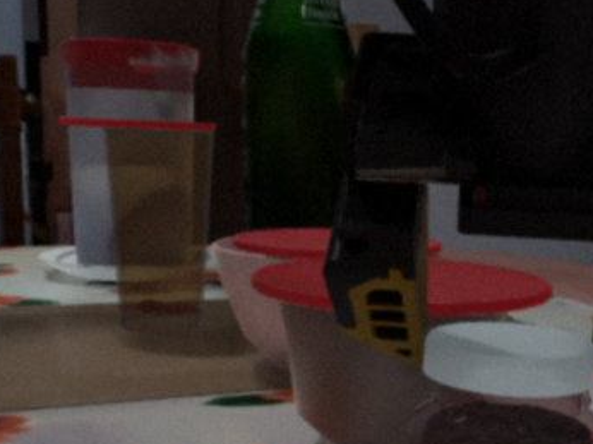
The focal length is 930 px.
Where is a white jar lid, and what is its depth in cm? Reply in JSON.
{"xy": [539, 355], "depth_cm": 28.3}
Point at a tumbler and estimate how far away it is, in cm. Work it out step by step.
Position in the image: (160, 223)
Opposite edges: (158, 129), (158, 334)
Apparent size = 334 − 129 = 205 px
Actual size ≈ 13.9 cm
Distance = focal length × actual size ÷ apparent size = 930 × 13.9 ÷ 205 = 63.1 cm
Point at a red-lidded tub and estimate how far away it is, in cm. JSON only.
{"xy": [472, 283], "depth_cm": 42.2}
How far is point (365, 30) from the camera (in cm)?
92.4
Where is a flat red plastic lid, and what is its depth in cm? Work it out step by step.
Position in the image: (185, 127)
Opposite edges: (60, 121), (215, 127)
Apparent size = √((215 − 60)² + (127 − 121)²) = 155 px
Actual size ≈ 10.0 cm
Distance = focal length × actual size ÷ apparent size = 930 × 10.0 ÷ 155 = 60.0 cm
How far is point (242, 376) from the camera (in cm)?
55.2
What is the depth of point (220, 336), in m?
0.652
